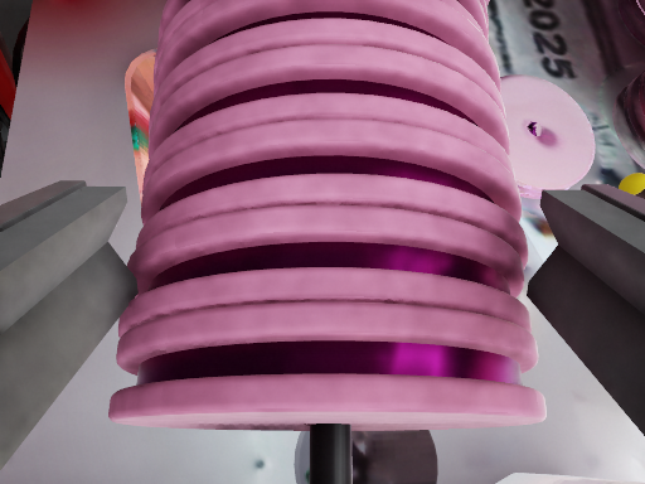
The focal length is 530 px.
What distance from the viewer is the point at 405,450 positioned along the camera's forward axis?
25.1 cm

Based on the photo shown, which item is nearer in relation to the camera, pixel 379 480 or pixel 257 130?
pixel 257 130

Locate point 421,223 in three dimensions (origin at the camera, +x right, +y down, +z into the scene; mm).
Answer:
(16, -3, 87)

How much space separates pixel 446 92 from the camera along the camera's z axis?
0.102 meters

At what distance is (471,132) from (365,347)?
46 mm

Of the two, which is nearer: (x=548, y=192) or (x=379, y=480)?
(x=548, y=192)

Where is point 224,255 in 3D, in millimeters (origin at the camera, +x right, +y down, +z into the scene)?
(-16, 2, 90)

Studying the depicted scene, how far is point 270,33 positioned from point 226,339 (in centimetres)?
5.6

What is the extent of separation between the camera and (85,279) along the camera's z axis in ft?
0.287

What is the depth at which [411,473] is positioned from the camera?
24.8cm

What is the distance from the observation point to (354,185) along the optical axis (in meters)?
0.086

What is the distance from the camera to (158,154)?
0.351ft

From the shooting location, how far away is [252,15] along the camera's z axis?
0.344 feet

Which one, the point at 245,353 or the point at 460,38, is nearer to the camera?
the point at 245,353

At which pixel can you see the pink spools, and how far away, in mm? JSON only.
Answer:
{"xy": [342, 228], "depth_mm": 83}

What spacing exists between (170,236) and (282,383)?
0.112 feet

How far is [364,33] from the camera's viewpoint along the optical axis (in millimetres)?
97

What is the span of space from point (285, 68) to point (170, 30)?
38 mm
